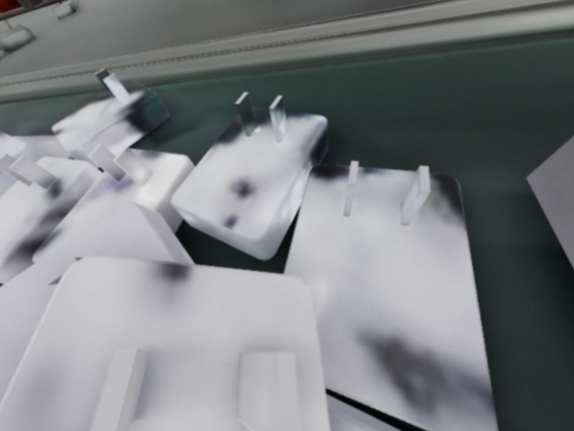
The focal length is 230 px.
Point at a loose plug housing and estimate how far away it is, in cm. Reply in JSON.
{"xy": [235, 200], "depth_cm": 7.0}
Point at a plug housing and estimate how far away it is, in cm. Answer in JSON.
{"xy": [387, 295], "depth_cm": 4.7}
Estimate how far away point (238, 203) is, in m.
0.069
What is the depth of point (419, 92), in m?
0.099
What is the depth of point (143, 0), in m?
0.364
